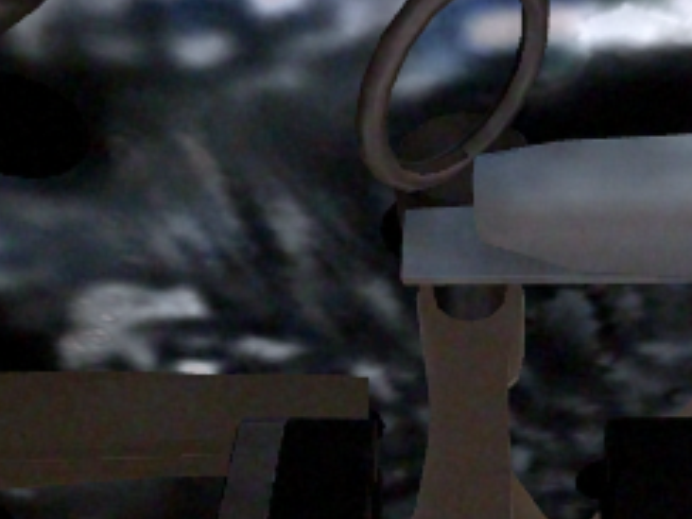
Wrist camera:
Operator: Is the surface at x=378, y=154 or is the surface at x=233, y=384 the farther one from the camera?
Robot: the surface at x=233, y=384
Operator: How far is the surface at x=242, y=404 from the surface at x=670, y=429? Roughly is fine.
Robot: 6 cm
Operator: I'm wondering how far the surface at x=233, y=384 is from the surface at x=38, y=429. Roughly is fine.
Robot: 3 cm
Operator: Depth reading at the surface at x=370, y=151? Roughly is fine.
Robot: 10 cm
